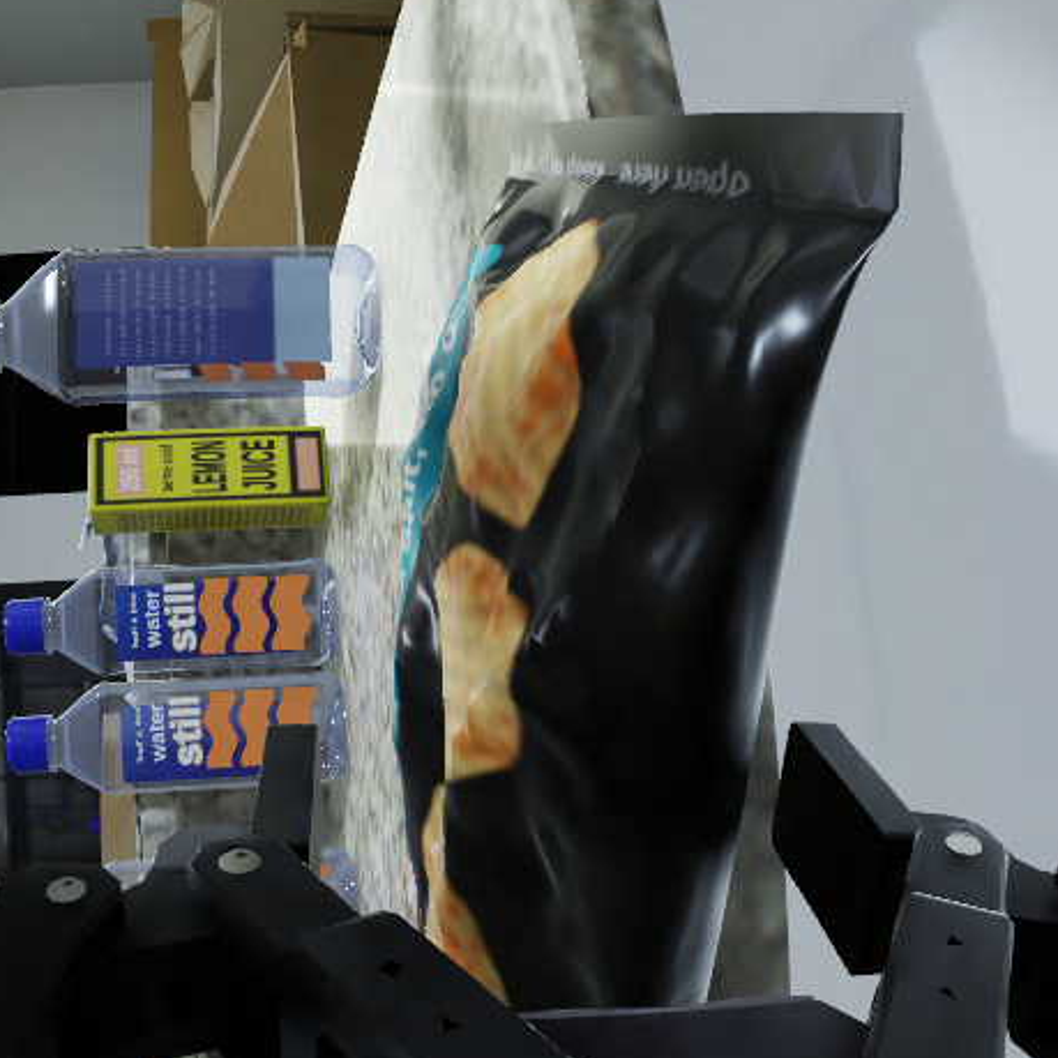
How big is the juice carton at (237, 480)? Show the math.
True span ~ 13.6 cm
Edges: (87, 492), (329, 473)
Apparent span = sqrt((329 - 87)**2 + (492 - 473)**2) = 243 px
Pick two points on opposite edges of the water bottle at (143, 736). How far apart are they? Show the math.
True span ~ 18.4 cm
Edges: (7, 744), (345, 726)
Apparent span = sqrt((345 - 7)**2 + (744 - 726)**2) = 338 px
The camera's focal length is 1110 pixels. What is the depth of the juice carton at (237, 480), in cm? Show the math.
Distance from the camera = focal length * true span / apparent span = 1110 * 13.6 / 243 = 62.1 cm
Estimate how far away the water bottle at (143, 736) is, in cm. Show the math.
Distance from the camera = focal length * true span / apparent span = 1110 * 18.4 / 338 = 60.4 cm
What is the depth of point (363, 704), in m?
0.544
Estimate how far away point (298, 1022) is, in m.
0.098
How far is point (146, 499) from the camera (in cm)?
60.1
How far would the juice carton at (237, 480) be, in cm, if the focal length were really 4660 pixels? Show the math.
Distance from the camera = focal length * true span / apparent span = 4660 * 13.6 / 243 = 260.8 cm
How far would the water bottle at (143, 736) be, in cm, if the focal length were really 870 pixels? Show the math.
Distance from the camera = focal length * true span / apparent span = 870 * 18.4 / 338 = 47.4 cm
